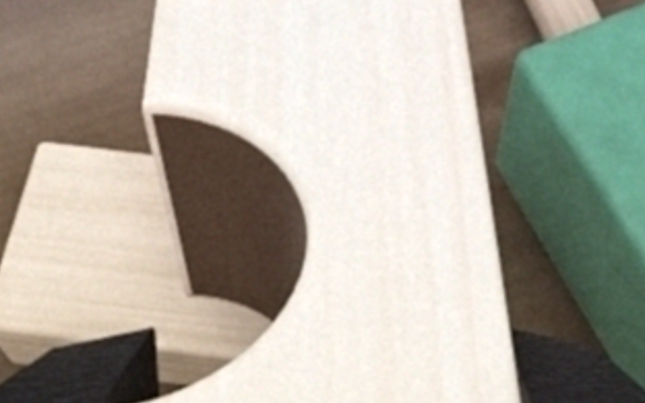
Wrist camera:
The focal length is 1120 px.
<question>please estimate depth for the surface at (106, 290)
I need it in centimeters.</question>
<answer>14.4</answer>
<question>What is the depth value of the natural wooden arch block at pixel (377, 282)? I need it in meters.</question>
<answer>0.081</answer>
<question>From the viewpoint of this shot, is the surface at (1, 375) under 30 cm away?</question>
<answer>yes</answer>
